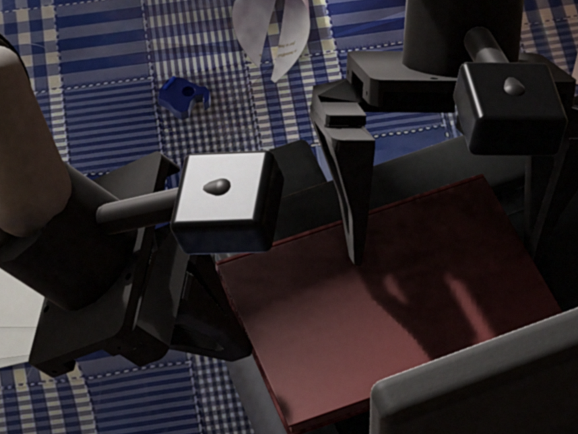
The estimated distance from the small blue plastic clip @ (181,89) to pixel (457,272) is 36.2 centimetres.
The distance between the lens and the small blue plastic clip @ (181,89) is 122.4 centimetres.
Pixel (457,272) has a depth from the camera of 91.9 centimetres.
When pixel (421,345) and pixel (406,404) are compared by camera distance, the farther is pixel (421,345).
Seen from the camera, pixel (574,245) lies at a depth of 97.6 centimetres.
